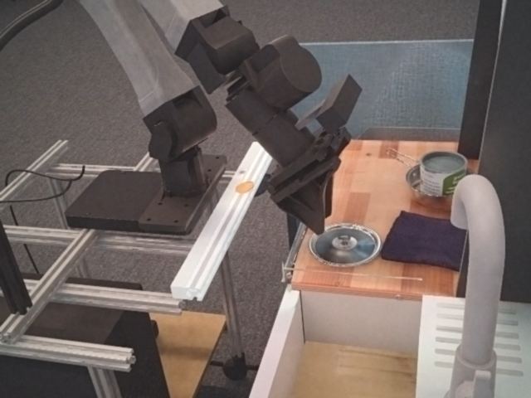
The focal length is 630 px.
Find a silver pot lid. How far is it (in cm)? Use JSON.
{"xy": [344, 242], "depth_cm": 81.9}
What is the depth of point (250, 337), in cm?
144.2
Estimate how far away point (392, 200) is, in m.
0.91
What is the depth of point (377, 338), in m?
0.79
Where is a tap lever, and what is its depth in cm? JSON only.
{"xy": [479, 383], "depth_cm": 47.9}
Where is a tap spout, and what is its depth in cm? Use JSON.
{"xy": [482, 303], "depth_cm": 50.6}
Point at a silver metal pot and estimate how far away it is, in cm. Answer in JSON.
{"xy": [413, 190], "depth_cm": 88.4}
